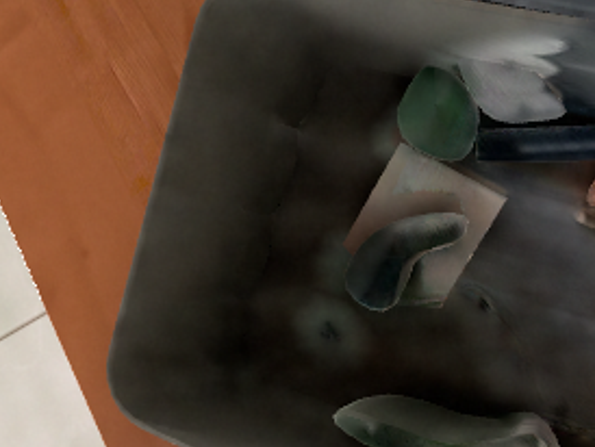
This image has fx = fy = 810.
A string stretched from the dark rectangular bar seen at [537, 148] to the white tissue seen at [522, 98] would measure 1.5 cm.
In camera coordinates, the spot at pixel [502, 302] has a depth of 25.6 cm.
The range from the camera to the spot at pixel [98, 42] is 32.0 cm.
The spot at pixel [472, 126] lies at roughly 25.3 cm from the camera.
